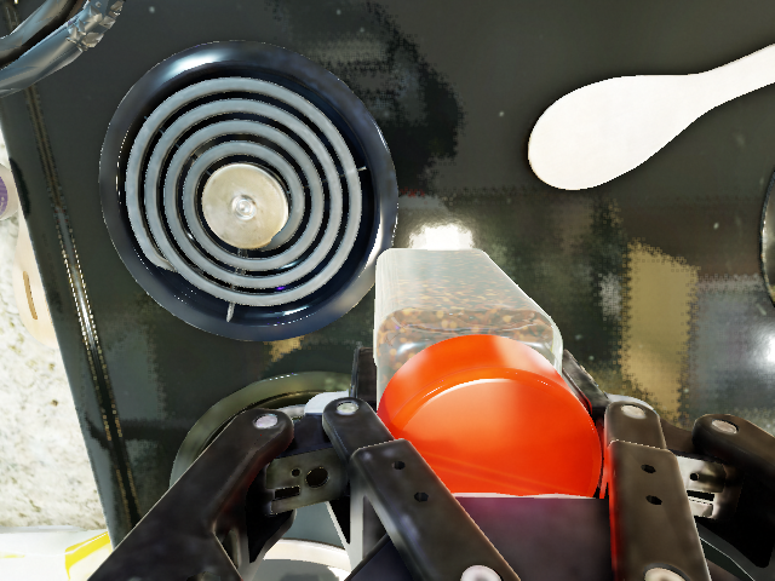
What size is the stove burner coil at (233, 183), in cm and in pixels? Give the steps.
Real span ≈ 14.4 cm
Endpoints: (146, 116), (340, 267)
Span in the image = √((340 - 146)² + (267 - 116)²) = 246 px
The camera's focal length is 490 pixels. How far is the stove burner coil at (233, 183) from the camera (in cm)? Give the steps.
Depth = focal length · real span / span in the image = 490 · 14.4 / 246 = 28.7 cm
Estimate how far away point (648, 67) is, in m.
0.289
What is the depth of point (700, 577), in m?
0.067
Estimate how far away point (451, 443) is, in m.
0.116
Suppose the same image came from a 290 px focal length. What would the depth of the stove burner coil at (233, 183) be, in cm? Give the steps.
Depth = focal length · real span / span in the image = 290 · 14.4 / 246 = 17.0 cm
